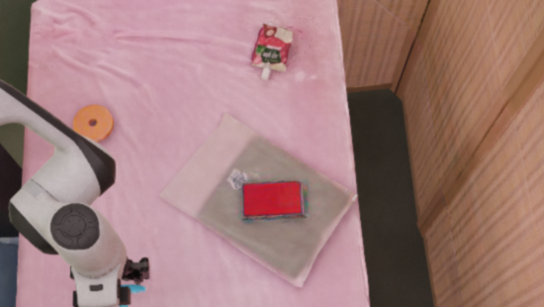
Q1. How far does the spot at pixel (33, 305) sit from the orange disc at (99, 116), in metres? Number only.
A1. 0.43

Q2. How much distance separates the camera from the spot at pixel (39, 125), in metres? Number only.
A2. 1.11

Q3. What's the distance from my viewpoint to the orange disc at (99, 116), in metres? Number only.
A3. 1.66

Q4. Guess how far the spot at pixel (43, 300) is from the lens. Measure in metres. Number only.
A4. 1.52

